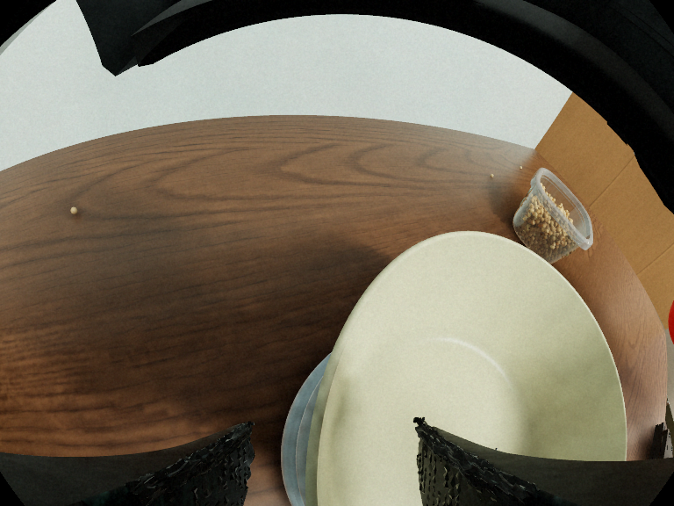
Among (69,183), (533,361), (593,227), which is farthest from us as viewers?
(593,227)

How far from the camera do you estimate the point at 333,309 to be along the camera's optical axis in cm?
18.1

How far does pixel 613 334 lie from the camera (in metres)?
0.278

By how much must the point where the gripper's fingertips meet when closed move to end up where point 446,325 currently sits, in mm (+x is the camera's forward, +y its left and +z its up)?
(72, -61, 18)

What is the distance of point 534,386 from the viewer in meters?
0.125

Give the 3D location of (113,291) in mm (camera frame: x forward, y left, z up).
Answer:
(138, 145, -25)

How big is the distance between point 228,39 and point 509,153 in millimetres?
616

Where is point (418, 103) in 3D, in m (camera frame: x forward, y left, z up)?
(0.391, -0.132, 0.242)

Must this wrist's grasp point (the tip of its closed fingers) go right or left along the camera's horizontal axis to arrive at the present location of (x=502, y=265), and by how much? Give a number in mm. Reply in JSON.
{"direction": "right", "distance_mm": 82}

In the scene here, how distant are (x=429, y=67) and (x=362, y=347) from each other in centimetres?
41.3

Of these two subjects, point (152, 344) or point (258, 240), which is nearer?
point (152, 344)

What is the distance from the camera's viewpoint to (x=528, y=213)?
28.5cm

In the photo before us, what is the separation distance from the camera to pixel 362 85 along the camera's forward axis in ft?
1.072

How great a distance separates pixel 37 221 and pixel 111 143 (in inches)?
4.61

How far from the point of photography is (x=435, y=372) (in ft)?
0.428

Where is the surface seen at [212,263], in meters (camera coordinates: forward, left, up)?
(0.174, 0.084, -0.007)

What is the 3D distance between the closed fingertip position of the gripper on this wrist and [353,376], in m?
0.041

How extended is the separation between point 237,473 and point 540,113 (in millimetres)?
894

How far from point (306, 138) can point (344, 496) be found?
1.036 ft

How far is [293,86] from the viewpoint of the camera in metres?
0.289

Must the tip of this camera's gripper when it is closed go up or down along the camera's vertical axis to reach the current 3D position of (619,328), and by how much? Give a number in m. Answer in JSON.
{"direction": "down", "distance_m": 0.077}

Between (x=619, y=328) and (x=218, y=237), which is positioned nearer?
(x=218, y=237)

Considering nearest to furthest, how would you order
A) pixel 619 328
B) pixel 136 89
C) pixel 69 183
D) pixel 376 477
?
1. pixel 376 477
2. pixel 69 183
3. pixel 136 89
4. pixel 619 328

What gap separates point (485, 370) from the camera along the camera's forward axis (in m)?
0.139

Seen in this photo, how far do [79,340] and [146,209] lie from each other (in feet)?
0.368

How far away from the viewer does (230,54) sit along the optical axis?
0.729ft

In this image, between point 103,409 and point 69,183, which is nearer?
point 103,409
